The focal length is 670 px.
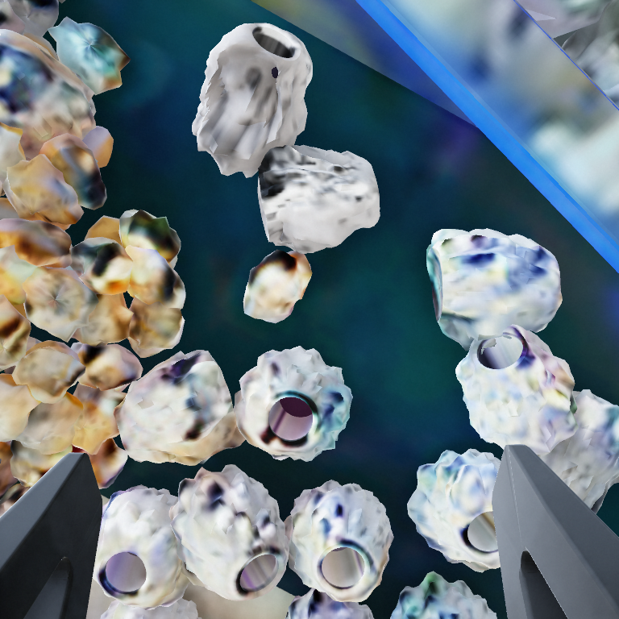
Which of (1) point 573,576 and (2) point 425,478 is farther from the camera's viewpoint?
(2) point 425,478

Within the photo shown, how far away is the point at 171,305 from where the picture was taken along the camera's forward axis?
0.235 m

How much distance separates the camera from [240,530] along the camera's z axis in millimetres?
223

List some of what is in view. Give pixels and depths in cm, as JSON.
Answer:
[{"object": "bumpy hollow bead", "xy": [532, 416], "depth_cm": 21.3}]

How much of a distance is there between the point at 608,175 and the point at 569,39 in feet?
0.187

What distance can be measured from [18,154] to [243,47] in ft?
0.265

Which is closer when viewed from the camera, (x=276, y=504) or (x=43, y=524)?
(x=43, y=524)

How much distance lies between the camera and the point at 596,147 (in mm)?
174

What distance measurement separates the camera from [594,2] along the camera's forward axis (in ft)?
0.633

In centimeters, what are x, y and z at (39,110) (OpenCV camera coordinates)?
(-8.8, -6.5, 21.7)

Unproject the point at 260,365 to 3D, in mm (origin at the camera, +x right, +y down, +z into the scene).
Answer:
(-17, 20, 234)

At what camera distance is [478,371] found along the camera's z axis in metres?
0.217

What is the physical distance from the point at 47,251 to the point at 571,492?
7.17 inches

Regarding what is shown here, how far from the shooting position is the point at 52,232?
0.722ft

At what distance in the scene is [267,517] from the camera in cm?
22.9

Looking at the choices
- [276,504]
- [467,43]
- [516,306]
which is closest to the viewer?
[467,43]

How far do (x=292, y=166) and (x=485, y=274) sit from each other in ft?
0.235

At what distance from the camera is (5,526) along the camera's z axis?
8.3 centimetres
